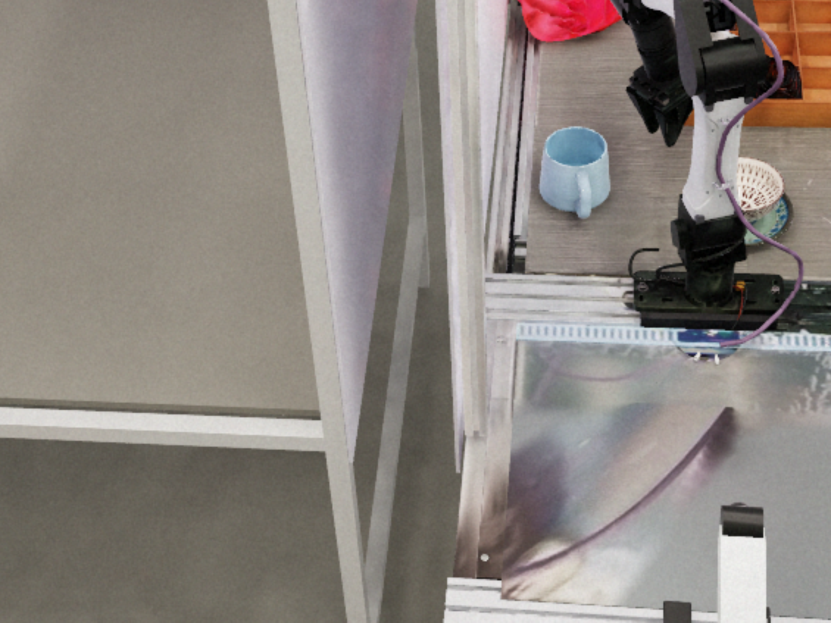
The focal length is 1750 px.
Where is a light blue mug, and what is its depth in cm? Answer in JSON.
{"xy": [575, 172], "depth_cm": 252.0}
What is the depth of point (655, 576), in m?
2.106
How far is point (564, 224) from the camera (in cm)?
255.8
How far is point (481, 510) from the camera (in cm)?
220.2
